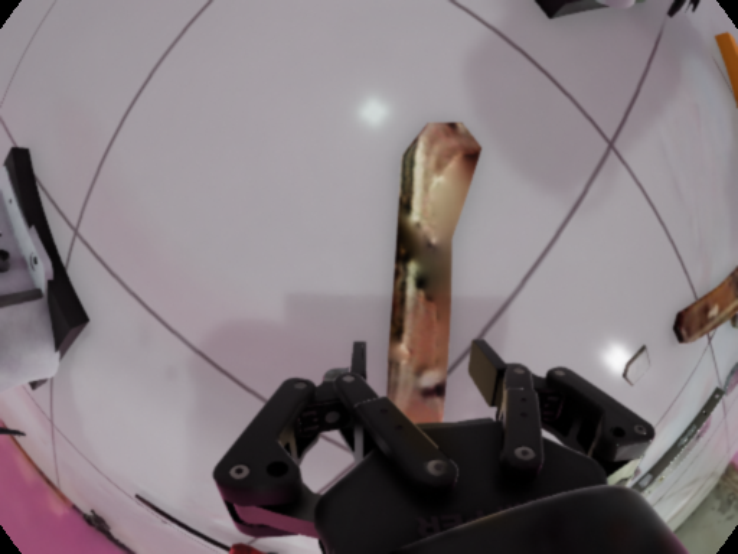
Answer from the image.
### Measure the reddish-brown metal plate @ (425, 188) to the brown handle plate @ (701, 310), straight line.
314 millimetres

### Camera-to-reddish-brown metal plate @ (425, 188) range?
160 millimetres

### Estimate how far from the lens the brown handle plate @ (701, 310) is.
175 millimetres

